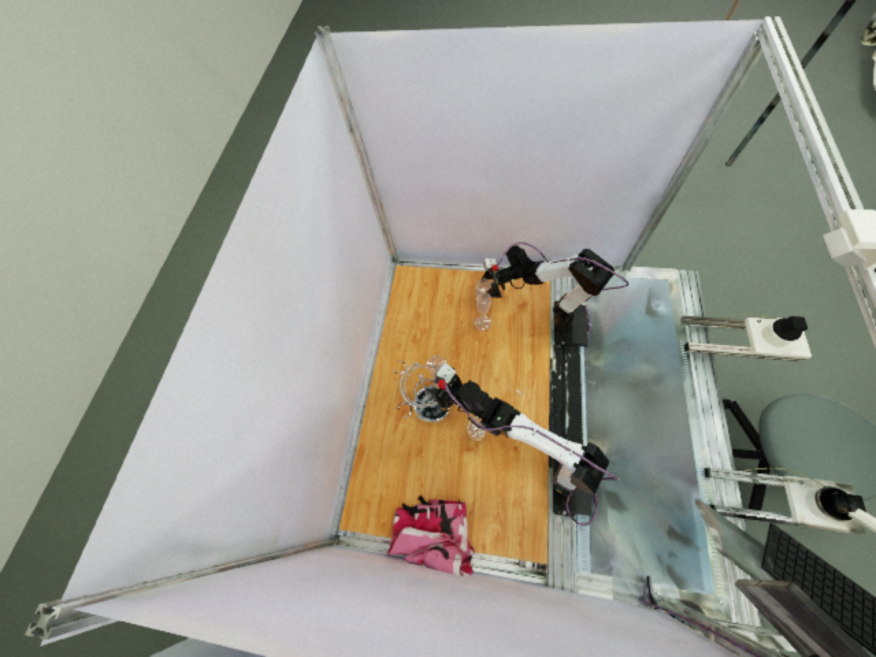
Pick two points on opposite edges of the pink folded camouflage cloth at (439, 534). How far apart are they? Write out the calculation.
Real span ≈ 25.3 cm
Endpoints: (393, 526), (468, 539)
Apparent span = √((468 − 393)² + (539 − 526)²) = 76 px
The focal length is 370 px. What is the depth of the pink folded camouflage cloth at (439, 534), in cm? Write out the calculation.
Depth = focal length × real span ÷ apparent span = 370 × 25.3 ÷ 76 = 123.2 cm
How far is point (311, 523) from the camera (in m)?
1.13
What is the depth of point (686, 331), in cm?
148.1
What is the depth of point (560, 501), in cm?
123.9
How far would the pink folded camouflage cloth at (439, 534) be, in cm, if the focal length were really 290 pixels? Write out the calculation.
Depth = focal length × real span ÷ apparent span = 290 × 25.3 ÷ 76 = 96.5 cm
